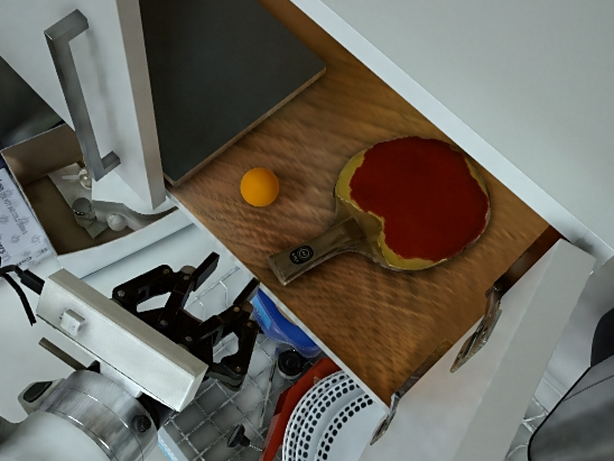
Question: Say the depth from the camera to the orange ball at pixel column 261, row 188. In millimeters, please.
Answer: 813

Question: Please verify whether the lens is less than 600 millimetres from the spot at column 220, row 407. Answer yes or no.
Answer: No

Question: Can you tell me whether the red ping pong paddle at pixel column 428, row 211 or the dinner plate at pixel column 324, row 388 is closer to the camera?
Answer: red ping pong paddle

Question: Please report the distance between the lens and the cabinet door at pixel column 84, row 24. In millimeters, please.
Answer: 612

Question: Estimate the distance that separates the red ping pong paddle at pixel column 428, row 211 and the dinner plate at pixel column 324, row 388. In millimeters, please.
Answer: 424

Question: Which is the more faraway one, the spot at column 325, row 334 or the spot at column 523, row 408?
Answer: spot at column 325, row 334

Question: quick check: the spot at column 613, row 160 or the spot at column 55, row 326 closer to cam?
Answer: spot at column 613, row 160

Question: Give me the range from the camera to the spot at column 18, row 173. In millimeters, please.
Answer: 1319

